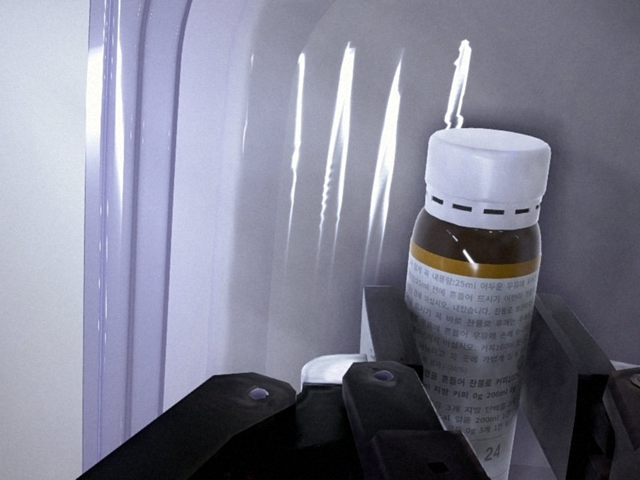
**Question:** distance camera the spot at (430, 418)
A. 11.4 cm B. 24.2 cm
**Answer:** A

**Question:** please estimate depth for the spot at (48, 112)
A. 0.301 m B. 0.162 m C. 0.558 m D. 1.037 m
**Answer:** B

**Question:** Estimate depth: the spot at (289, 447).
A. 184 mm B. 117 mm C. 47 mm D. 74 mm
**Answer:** B

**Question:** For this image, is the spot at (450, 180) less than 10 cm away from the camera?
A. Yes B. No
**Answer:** B

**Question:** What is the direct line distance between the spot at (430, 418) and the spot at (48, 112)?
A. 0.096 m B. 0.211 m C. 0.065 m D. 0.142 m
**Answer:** A

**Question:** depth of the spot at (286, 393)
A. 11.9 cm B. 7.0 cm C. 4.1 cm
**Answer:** A

